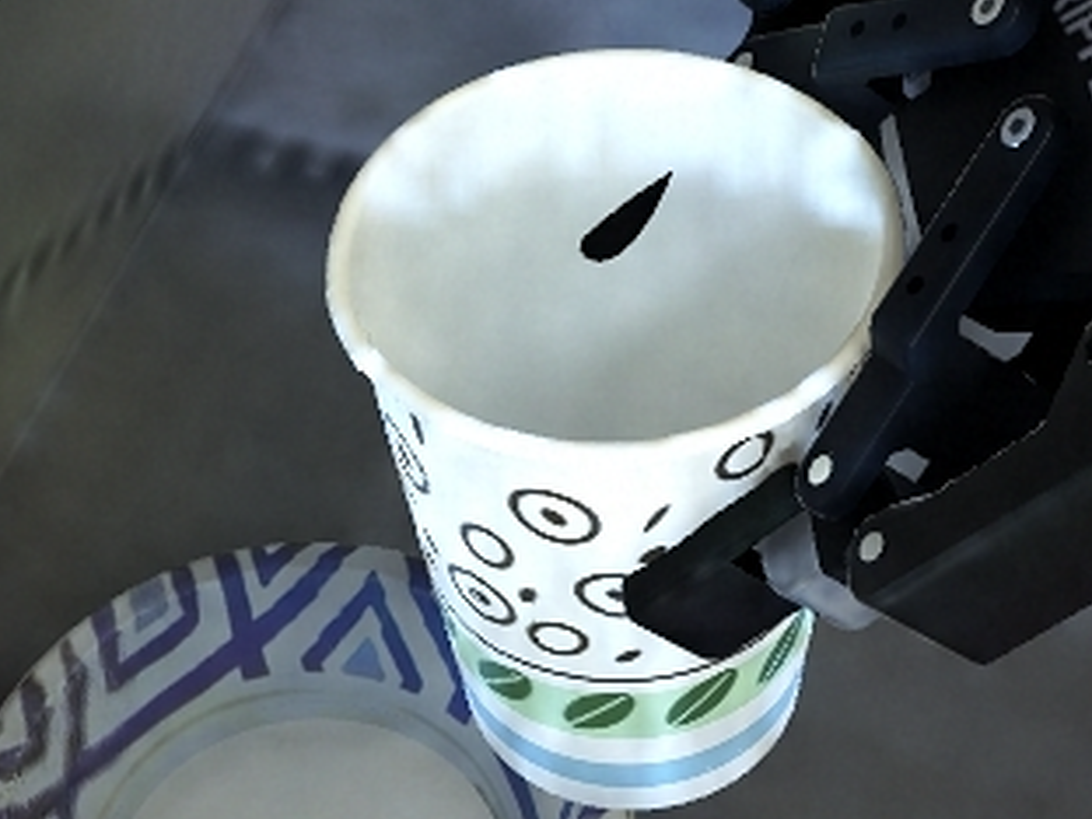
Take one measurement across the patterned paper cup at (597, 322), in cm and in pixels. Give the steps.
Physical size: about 12.6 cm
Opposite edges: (493, 749), (664, 53)
Size in pixels = sqrt((664 - 493)^2 + (749 - 53)^2) = 717 px
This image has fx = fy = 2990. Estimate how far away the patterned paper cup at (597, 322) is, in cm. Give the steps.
Distance = focal length * physical size / size in pixels = 2990 * 12.6 / 717 = 52.5 cm
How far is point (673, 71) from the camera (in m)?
0.483
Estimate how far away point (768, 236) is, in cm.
49.7
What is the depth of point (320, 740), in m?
0.725
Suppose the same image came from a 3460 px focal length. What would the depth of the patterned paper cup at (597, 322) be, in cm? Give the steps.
Distance = focal length * physical size / size in pixels = 3460 * 12.6 / 717 = 60.8 cm
